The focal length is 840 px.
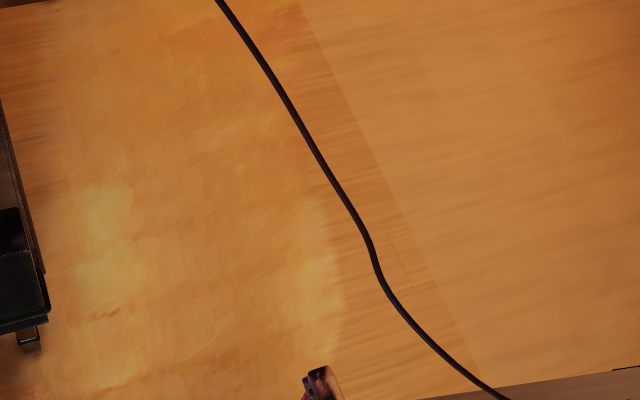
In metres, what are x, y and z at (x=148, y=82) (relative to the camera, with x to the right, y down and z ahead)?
(-0.373, -0.256, 1.826)

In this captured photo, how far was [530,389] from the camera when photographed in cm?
80.0

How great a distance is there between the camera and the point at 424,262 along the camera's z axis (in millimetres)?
1718

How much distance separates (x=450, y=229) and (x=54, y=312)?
0.808 m

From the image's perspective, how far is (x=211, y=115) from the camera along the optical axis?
1.811 meters

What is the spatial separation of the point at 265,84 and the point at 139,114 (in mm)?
289

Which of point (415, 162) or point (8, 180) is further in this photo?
point (415, 162)

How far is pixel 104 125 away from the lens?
1752 millimetres

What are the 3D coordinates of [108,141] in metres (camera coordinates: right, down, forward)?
(-0.437, -0.121, 1.734)

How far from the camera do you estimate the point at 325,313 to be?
162.3 centimetres

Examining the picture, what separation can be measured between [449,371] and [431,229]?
1.010 ft

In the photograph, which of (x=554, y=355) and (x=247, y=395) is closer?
(x=247, y=395)

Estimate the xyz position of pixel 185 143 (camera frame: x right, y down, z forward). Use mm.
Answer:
(-282, -119, 1764)

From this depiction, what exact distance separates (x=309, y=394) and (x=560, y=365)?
1.083 metres

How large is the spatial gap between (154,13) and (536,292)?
1050mm

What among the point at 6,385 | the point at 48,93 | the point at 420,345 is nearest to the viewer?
the point at 6,385

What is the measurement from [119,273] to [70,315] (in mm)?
119

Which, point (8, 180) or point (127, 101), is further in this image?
point (127, 101)

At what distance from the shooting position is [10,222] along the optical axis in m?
0.737

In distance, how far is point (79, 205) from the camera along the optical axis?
1650 mm

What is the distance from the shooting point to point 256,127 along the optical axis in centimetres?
181.5

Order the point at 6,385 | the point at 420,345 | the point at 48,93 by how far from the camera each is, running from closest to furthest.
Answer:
the point at 6,385
the point at 420,345
the point at 48,93

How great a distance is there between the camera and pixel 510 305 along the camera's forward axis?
1.702 metres
